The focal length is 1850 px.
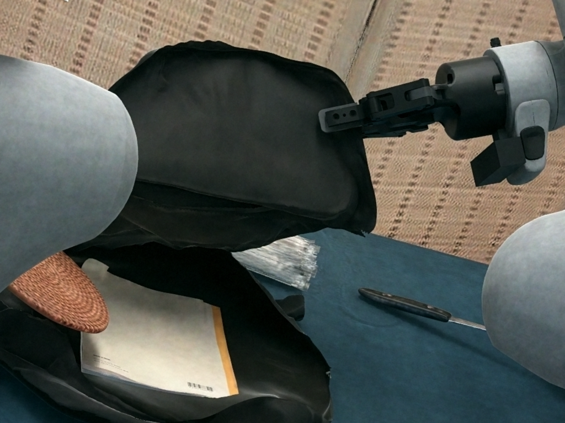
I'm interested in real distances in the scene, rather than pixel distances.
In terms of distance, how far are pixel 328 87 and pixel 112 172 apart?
67.2 cm

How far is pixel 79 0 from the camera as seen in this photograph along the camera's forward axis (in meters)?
2.19

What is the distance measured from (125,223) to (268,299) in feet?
0.66

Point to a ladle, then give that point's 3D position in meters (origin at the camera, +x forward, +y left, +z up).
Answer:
[381, 297], at (1.978, -0.106, -0.092)

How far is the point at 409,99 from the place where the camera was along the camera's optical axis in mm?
1683

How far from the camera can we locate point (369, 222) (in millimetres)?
1733

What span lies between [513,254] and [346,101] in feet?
1.87

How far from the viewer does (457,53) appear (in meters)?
2.20

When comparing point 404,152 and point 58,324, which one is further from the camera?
point 404,152

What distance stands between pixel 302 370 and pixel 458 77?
0.32 meters

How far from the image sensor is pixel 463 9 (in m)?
2.17

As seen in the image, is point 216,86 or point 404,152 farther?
point 404,152

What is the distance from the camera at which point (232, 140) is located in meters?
1.67

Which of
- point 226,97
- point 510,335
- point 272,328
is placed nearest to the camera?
point 510,335

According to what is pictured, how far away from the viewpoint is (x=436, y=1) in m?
2.14

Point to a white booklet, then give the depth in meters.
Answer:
(190, 344), 1.717 meters

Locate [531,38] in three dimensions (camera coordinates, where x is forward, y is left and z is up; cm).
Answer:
(227.0, -30.6, 21.3)

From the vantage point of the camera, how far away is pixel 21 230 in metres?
1.08

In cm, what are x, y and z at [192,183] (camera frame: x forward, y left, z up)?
(164.9, 8.0, 2.5)
